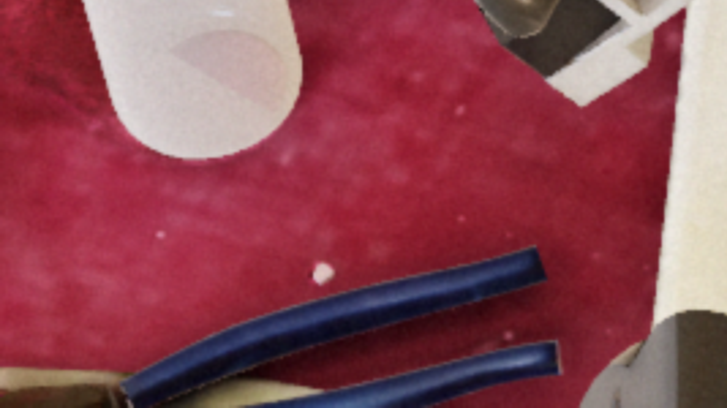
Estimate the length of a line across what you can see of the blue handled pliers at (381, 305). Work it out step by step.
Real span ≈ 12.7 cm
Edge pixels: (120, 388), (539, 255)
Span in pixels = √((539 - 120)² + (388 - 255)²) = 440 px
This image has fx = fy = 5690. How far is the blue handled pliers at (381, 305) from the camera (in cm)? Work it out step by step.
Depth = focal length · real span / span in pixels = 5690 · 12.7 / 440 = 164.2 cm
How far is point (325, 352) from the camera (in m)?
1.672
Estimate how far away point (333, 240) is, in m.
1.699
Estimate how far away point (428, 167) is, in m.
1.713
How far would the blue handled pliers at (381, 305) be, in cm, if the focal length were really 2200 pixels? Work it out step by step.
Depth = focal length · real span / span in pixels = 2200 · 12.7 / 440 = 63.5 cm
